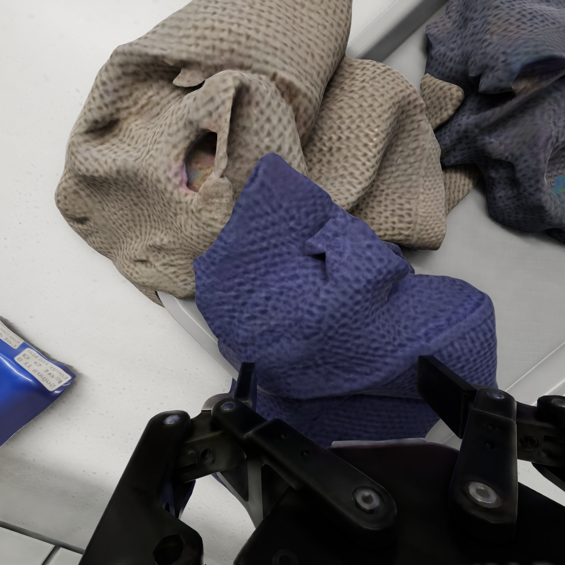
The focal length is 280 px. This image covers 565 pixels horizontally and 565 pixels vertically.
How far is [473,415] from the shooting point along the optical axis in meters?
0.088

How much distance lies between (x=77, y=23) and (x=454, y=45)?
0.818 ft

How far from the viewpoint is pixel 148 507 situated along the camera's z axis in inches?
2.56

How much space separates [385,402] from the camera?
19.1cm

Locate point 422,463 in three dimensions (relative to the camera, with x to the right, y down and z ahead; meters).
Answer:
(0.039, 0.050, 0.079)

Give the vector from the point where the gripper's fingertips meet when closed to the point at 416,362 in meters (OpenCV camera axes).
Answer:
(0.049, -0.002, 0.000)

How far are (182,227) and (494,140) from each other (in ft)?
0.654

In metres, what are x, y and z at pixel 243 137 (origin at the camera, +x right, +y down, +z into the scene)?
(-0.019, -0.072, 0.141)

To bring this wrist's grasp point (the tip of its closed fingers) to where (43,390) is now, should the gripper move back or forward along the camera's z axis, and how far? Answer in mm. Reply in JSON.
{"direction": "forward", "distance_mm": 34}

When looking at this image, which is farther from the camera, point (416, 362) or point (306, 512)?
point (416, 362)

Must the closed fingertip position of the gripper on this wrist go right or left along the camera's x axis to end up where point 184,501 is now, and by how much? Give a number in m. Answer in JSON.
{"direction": "left", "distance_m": 0.061}

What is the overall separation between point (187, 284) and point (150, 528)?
0.468ft

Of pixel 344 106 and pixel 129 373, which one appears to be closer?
pixel 344 106

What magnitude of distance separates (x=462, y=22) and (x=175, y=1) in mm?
188

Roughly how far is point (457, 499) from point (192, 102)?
16.4cm

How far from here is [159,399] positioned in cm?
23.0

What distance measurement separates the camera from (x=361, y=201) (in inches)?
7.99

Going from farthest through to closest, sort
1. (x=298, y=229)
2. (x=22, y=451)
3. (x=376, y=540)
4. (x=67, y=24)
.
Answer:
(x=22, y=451) > (x=67, y=24) > (x=298, y=229) > (x=376, y=540)

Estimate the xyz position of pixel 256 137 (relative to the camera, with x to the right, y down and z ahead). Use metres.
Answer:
(-0.013, -0.071, 0.139)

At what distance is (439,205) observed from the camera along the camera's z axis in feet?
0.607

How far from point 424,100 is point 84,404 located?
1.133ft

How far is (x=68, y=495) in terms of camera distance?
23.8 cm

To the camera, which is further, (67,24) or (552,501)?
(67,24)

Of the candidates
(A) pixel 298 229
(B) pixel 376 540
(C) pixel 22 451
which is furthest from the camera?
(C) pixel 22 451

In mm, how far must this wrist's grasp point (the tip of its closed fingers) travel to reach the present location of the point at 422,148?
148

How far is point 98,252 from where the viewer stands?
21.2 cm

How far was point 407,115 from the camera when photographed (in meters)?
0.177
